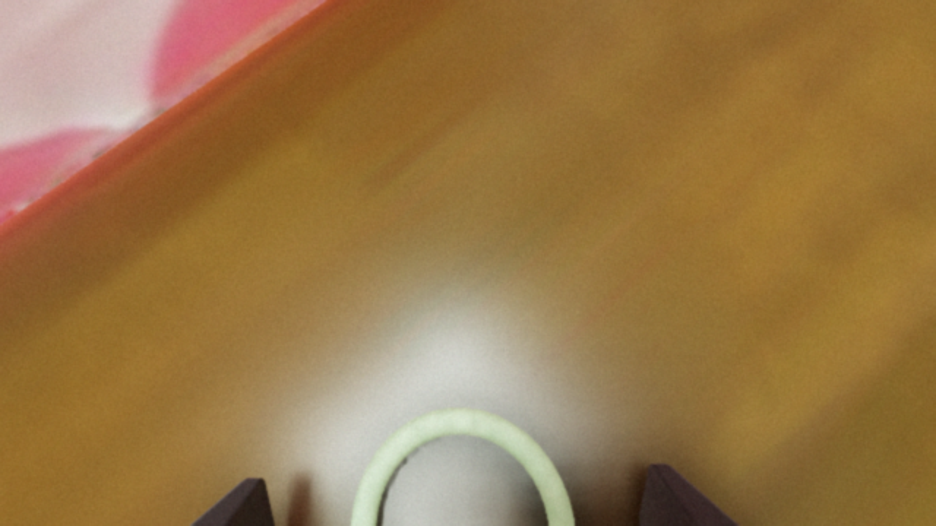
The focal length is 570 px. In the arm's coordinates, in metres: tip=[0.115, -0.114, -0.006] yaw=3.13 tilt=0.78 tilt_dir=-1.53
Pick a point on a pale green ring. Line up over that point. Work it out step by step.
Pale green ring: at (446, 417)
Going straight down, the gripper lands at: (461, 490)
Offset right in the picture ≈ -0.002 m
Offset up in the picture ≈ 0.013 m
Picture right, in the arm's axes = (cos(yaw), sin(yaw)) = (cos(3.13), sin(3.13)) = (-1.000, 0.012)
Picture up, in the arm's axes = (-sin(yaw), cos(yaw)) = (-0.012, -1.000)
Move = offset right × picture right + offset up × picture up = -0.002 × (-1.000, 0.012) + 0.013 × (-0.012, -1.000) = (0.002, -0.013) m
Goal = tip + move = (0.115, -0.114) + (0.002, -0.013) = (0.117, -0.127) m
Length of the move = √(0.002² + (-0.013)²) = 0.013 m
Already lined up (within 0.02 m)? 0.013 < 0.02, so yes
